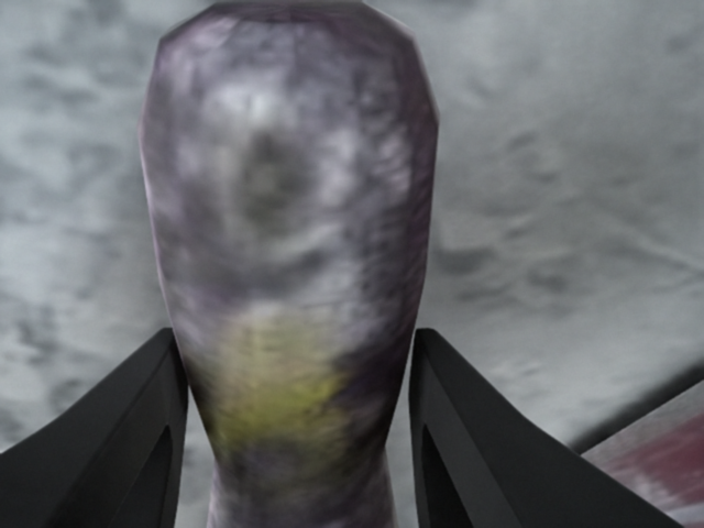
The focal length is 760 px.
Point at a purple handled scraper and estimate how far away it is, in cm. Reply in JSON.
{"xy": [308, 139], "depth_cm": 7.7}
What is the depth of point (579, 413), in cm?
17.9
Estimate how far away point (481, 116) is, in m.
0.124
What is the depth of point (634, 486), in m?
0.183
